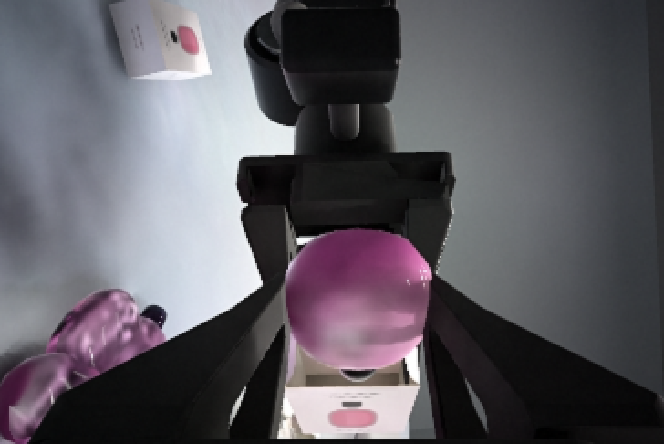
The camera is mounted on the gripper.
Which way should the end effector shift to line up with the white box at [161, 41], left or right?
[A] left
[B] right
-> A
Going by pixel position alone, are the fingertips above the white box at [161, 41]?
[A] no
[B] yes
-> A
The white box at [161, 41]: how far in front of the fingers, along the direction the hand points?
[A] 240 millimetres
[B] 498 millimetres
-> A
